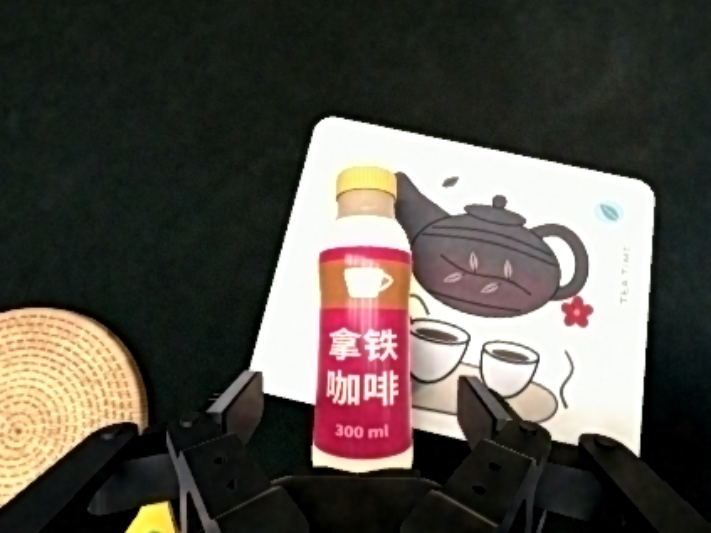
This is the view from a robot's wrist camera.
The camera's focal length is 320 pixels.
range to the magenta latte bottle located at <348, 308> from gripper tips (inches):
1.6
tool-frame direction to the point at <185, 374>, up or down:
down
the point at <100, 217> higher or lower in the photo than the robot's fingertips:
higher
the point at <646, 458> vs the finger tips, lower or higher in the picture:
lower
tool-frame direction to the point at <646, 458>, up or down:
down
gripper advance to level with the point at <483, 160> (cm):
10.9
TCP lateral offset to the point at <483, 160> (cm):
right by 9.3
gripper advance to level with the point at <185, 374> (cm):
7.1
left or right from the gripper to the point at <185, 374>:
left
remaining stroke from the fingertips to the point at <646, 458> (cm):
6.0
